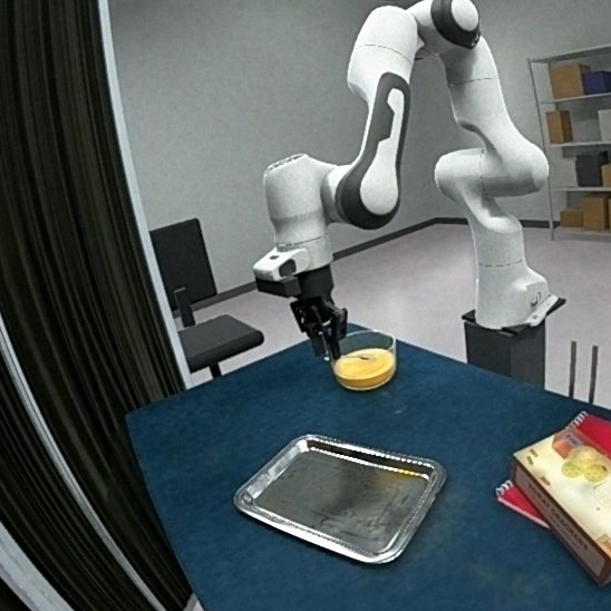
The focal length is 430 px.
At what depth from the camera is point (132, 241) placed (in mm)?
1033

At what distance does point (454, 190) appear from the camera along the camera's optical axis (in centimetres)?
84.7

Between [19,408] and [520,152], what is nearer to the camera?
[19,408]

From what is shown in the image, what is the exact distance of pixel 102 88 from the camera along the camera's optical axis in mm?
910

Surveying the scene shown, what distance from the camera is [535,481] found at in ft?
1.34

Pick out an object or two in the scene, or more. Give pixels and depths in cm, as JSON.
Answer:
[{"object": "silver tray", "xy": [322, 498], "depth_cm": 54.8}]

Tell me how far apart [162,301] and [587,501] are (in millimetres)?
1046

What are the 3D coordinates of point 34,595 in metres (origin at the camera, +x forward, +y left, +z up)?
(0.247, 0.219, -0.240)

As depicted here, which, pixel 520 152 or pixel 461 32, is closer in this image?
pixel 461 32

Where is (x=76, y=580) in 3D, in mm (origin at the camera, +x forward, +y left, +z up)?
(412, 284, -347)

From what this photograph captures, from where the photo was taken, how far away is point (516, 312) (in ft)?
2.80

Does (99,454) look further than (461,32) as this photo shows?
Yes

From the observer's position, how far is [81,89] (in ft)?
2.76

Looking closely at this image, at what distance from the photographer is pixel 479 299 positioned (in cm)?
91.3

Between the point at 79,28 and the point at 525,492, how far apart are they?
1.27m

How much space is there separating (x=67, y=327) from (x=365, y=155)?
2.201 feet

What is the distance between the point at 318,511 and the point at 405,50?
0.72 m

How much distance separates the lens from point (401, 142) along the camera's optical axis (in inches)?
23.92
